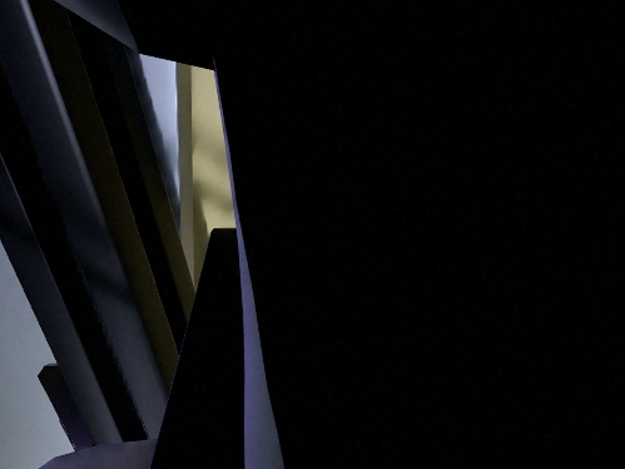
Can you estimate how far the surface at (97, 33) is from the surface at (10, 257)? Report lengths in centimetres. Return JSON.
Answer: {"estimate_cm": 4.8}
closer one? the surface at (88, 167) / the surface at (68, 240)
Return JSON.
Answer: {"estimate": "surface at (88, 167)"}
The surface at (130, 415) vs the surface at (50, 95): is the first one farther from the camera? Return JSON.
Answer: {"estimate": true}
